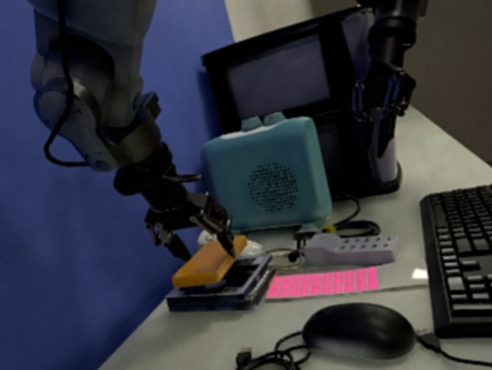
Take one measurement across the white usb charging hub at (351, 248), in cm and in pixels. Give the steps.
True size ≈ 14.2 cm
Endpoints: (303, 250), (400, 247)
Size in pixels = √((400 - 303)² + (250 - 247)²) = 97 px
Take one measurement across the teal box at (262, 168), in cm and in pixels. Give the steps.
True size ≈ 22.4 cm
Endpoints: (252, 117), (275, 227)
Size in pixels = √((275 - 252)² + (227 - 117)²) = 112 px
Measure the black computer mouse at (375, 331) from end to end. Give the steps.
True size ≈ 10.8 cm
Endpoints: (307, 320), (415, 339)
Size in pixels = √((415 - 307)² + (339 - 320)²) = 110 px
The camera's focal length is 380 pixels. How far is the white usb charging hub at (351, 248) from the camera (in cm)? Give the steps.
Distance from the camera = focal length · true size / size in pixels = 380 · 14.2 / 97 = 55.6 cm
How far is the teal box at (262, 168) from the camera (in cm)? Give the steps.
Distance from the camera = focal length · true size / size in pixels = 380 · 22.4 / 112 = 76.0 cm
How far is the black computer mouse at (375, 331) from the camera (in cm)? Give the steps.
Distance from the camera = focal length · true size / size in pixels = 380 · 10.8 / 110 = 37.3 cm
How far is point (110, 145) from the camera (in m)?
0.381
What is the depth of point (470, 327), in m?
0.359
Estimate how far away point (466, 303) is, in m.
0.385
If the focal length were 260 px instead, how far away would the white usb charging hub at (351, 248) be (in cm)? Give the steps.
Distance from the camera = focal length · true size / size in pixels = 260 · 14.2 / 97 = 38.1 cm
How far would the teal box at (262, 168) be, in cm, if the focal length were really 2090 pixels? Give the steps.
Distance from the camera = focal length · true size / size in pixels = 2090 · 22.4 / 112 = 418.0 cm
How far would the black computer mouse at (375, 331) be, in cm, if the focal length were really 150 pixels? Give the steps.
Distance from the camera = focal length · true size / size in pixels = 150 · 10.8 / 110 = 14.7 cm
